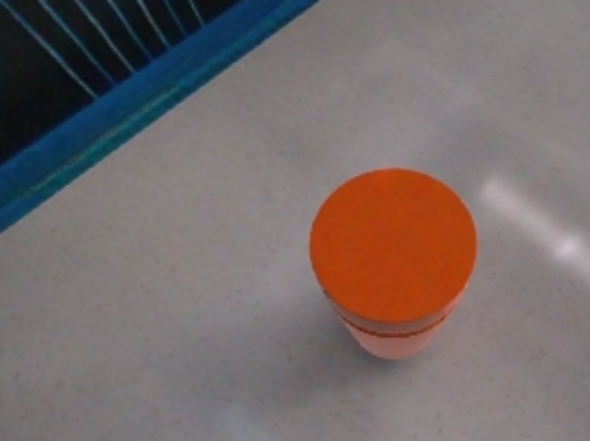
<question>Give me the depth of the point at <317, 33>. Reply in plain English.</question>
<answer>It's 0.315 m away.</answer>
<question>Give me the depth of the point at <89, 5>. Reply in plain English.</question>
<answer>It's 0.317 m away.</answer>
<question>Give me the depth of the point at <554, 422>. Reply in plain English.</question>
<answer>It's 0.132 m away.</answer>
